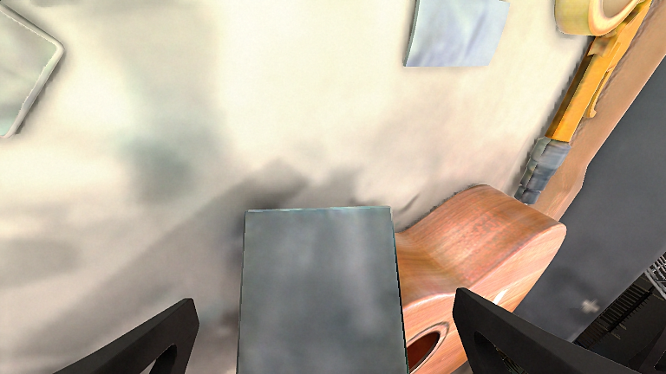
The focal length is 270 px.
### Farther one, the yellow air blow gun at (586, 89) or the surface at (436, 308)?
The yellow air blow gun at (586, 89) is further away.

### Which is nearer to the camera, would you say: the surface at (498, 38) or the surface at (170, 113)?
Pretty sure it's the surface at (170, 113).

### What is the distance between the camera and the surface at (154, 77)? I need it in inches.
The surface at (154, 77) sits about 3.5 inches away.

### Estimate the real-world distance between the yellow air blow gun at (586, 89) and the surface at (154, 77). I need it in inches.
Roughly 13.0 inches.

### I need to know which is nearer the camera, the surface at (414, 226) or the surface at (495, 357).
The surface at (495, 357), by the look of it.

